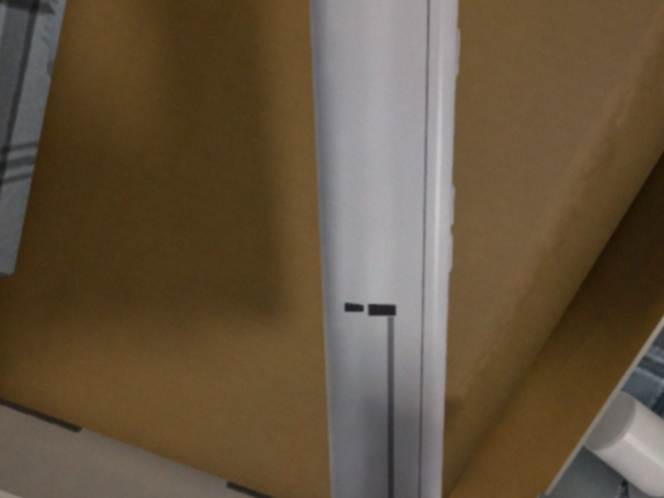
**From this vantage point, how far off is point x=287, y=10?**
Roughly 17.0 centimeters.

**I need to know which is nearer the camera, point x=67, y=191 or the long white case at x=365, y=204.**
The long white case at x=365, y=204.

**Estimate the camera's range to point x=411, y=472.**
Roughly 7.5 centimeters.

**Compare the depth of point x=319, y=455 and point x=583, y=113. Which is farther?**
Point x=319, y=455.

**What's the depth to point x=189, y=175?**
Roughly 18.6 centimeters.

**Point x=90, y=275 closer than 30 centimeters to the lens?**
Yep.

